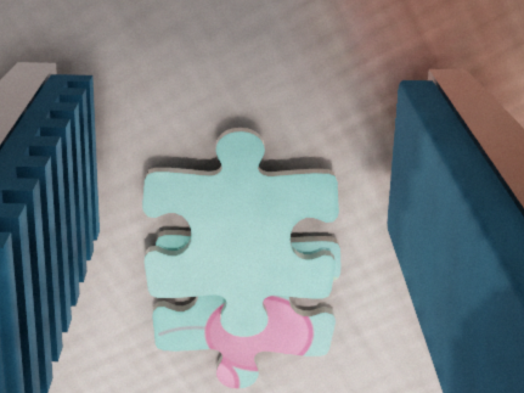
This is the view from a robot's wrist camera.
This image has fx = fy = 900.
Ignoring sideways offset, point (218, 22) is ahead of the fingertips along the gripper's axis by 9 millimeters.
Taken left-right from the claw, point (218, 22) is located 2 millimeters to the left.
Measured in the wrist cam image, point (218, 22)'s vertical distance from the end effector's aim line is 11 millimeters up.
